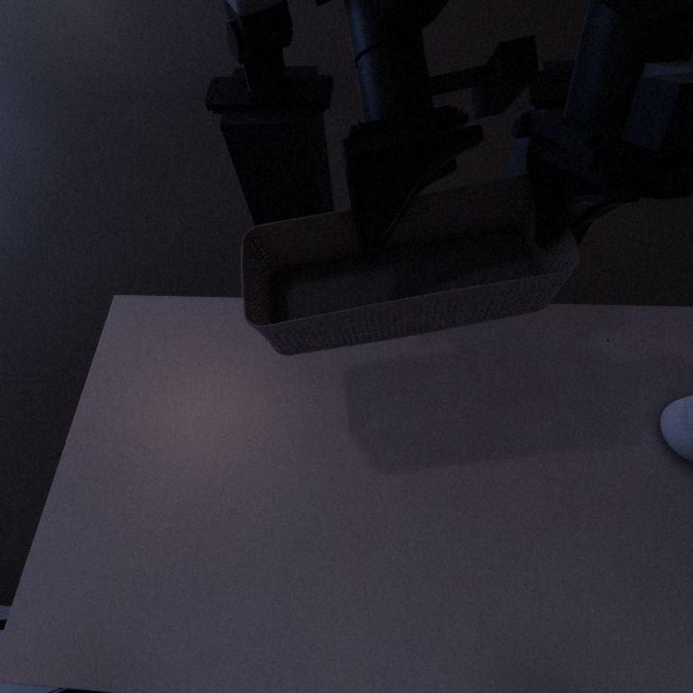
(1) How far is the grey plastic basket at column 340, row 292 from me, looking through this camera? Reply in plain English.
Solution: 40.4 cm or so.
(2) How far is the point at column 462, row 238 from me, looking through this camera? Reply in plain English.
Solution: 41.3 cm or so.
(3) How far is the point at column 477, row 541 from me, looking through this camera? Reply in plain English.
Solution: 43.0 cm or so.
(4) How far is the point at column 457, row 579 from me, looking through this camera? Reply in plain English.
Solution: 41.7 cm or so.
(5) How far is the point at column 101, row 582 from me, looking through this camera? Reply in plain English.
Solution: 43.4 cm or so.
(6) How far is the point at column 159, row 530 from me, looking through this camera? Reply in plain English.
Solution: 45.2 cm or so.
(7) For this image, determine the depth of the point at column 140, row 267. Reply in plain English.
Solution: 155.4 cm or so.
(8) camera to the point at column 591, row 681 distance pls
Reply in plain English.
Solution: The point at column 591, row 681 sits about 37.9 cm away.
